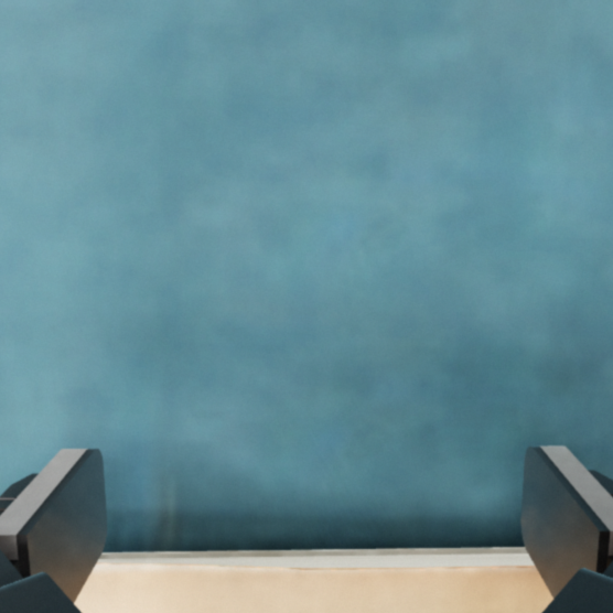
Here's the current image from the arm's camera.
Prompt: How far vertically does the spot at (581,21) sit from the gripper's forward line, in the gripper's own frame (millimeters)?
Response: 95 mm up relative to the gripper axis.

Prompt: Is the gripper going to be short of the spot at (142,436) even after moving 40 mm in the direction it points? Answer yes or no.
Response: No.

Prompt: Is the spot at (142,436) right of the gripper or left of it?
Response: Left.

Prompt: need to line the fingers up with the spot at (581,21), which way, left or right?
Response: Right, that's it.

